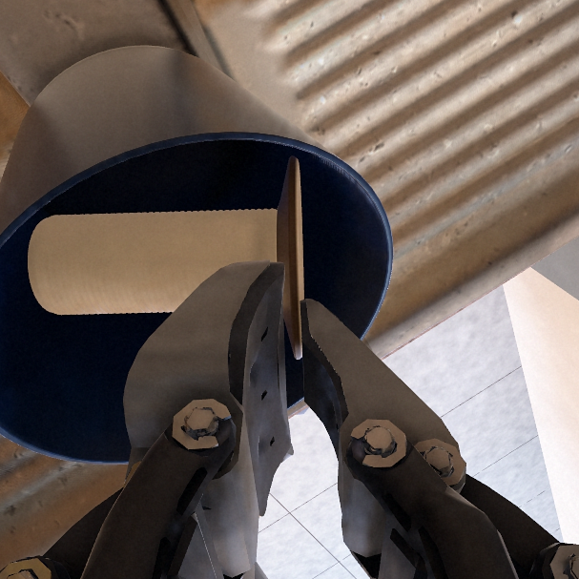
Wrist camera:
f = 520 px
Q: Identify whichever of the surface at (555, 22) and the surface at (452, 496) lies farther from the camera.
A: The surface at (555, 22)
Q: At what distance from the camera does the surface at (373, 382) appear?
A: 10.0 centimetres
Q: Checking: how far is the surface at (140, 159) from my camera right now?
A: 24.3 centimetres
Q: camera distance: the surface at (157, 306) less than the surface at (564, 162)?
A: Yes
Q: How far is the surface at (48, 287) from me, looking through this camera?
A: 13.8 centimetres
